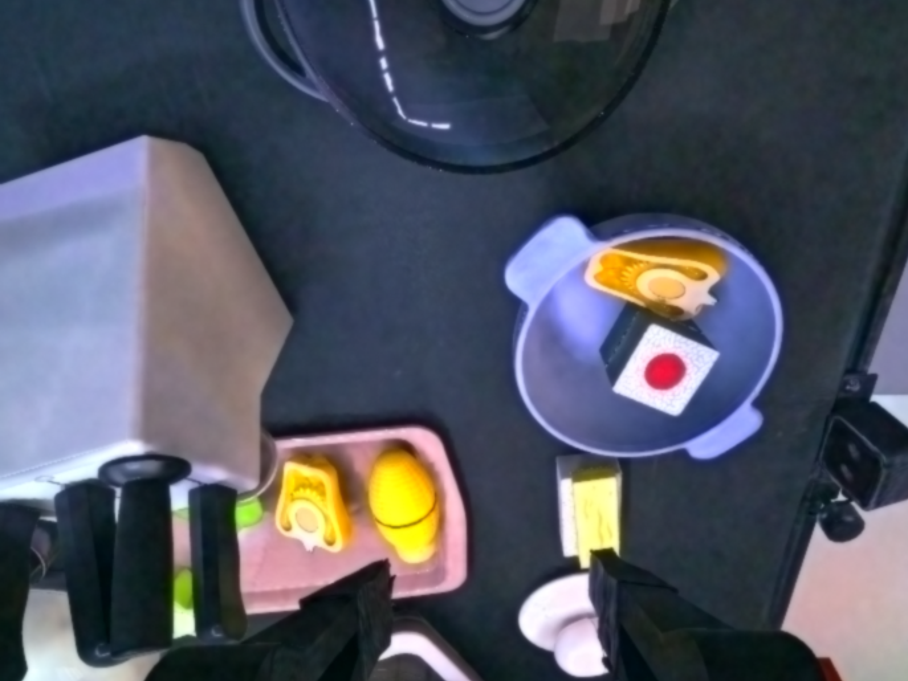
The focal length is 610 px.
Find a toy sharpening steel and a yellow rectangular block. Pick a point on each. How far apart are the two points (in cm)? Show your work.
Toy sharpening steel: at (139, 497), depth: about 18.2 cm
Yellow rectangular block: at (587, 496), depth: about 35.1 cm
Gap across the image: about 15.9 cm
Depth gap = 35.1 - 18.2 = 16.9 cm
Distance = sqrt(gap across the image^2 + depth gap^2) = sqrt(15.9^2 + 16.9^2) = 23.2 cm
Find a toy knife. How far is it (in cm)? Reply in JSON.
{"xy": [227, 623], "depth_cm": 20.3}
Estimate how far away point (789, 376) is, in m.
0.351
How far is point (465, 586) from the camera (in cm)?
44.1
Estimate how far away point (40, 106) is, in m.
0.247
